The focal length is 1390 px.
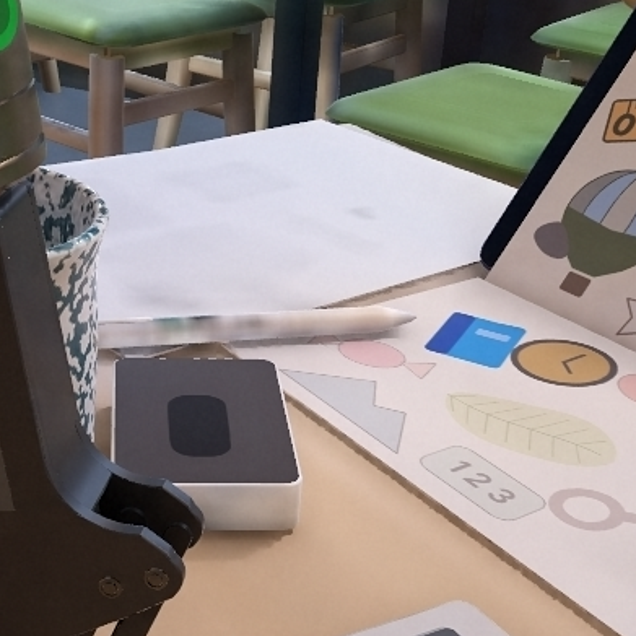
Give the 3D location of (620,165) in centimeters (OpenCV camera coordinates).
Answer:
(13.3, -6.7, 61.6)

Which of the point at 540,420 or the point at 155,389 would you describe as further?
the point at 540,420

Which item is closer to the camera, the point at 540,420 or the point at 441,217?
the point at 540,420

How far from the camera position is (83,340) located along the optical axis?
16.52 inches

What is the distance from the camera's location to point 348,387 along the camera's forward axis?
1.704 feet

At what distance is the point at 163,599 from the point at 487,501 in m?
0.191

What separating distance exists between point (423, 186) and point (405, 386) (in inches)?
9.49

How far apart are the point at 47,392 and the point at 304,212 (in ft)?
1.396

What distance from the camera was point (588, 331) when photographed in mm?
585

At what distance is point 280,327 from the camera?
0.549 metres

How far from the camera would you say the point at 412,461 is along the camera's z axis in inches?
18.59

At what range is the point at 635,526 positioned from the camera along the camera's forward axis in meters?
0.444

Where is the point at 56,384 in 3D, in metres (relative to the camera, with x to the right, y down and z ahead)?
(-0.053, 0.014, 0.281)

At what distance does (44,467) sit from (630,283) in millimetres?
368

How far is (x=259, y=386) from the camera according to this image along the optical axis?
48.1 centimetres

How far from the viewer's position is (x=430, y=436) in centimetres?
48.9

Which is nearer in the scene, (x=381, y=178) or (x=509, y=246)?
(x=509, y=246)
